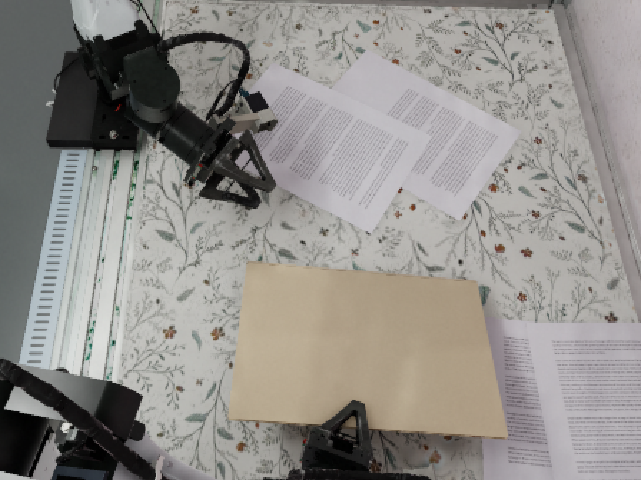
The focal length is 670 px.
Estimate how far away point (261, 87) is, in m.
1.09
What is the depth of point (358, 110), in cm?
107.6
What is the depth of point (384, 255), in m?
0.95
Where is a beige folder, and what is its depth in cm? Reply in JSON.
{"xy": [411, 339], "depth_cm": 81.9}
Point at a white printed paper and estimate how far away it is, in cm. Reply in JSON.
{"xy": [638, 387], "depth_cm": 87.5}
